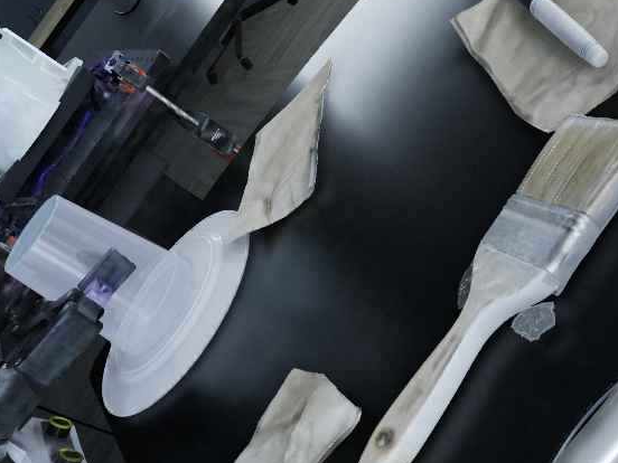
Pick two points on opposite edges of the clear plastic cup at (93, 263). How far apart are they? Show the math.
Physical size ≈ 13.2 cm
Edges: (29, 221), (175, 318)
Size in the image = sqrt((175 - 29)^2 + (318 - 221)^2) = 175 px
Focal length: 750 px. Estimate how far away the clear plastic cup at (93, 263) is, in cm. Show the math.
Depth = focal length * physical size / size in the image = 750 * 13.2 / 175 = 56.6 cm
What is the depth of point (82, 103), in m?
0.923
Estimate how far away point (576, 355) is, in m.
0.295
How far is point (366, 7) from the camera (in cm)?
66.3
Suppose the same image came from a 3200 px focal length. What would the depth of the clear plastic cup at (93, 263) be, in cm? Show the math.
Depth = focal length * physical size / size in the image = 3200 * 13.2 / 175 = 241.4 cm
